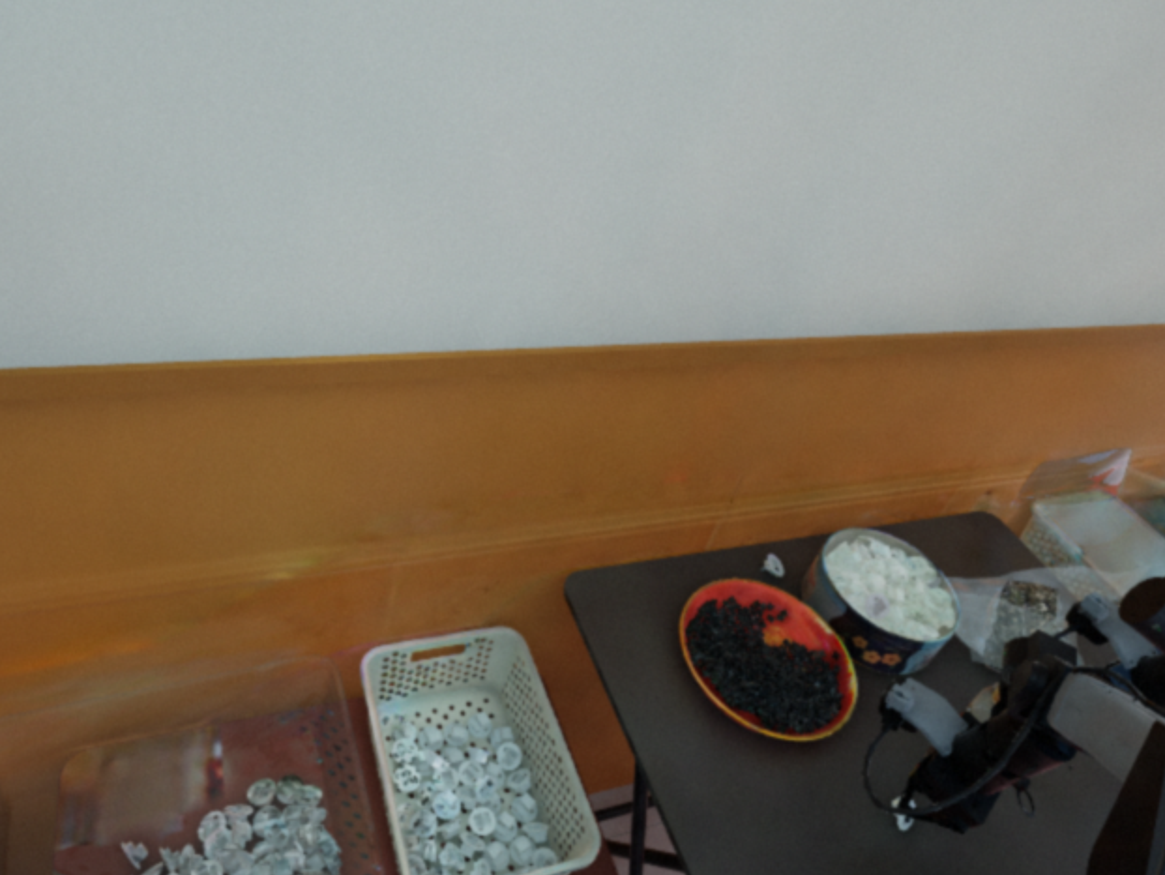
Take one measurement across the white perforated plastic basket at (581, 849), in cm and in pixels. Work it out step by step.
Physical size ≈ 22.6 cm
Edges: (382, 791), (569, 752)
Apparent size = √((569 - 382)² + (791 - 752)²) = 191 px
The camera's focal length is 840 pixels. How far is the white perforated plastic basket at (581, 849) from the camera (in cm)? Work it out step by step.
Distance from the camera = focal length × physical size / apparent size = 840 × 22.6 / 191 = 99.4 cm
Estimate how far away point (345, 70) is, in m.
0.620
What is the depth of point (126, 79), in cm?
57.6
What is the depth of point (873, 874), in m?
0.881
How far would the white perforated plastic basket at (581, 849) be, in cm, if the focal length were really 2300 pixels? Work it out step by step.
Distance from the camera = focal length × physical size / apparent size = 2300 × 22.6 / 191 = 272.1 cm
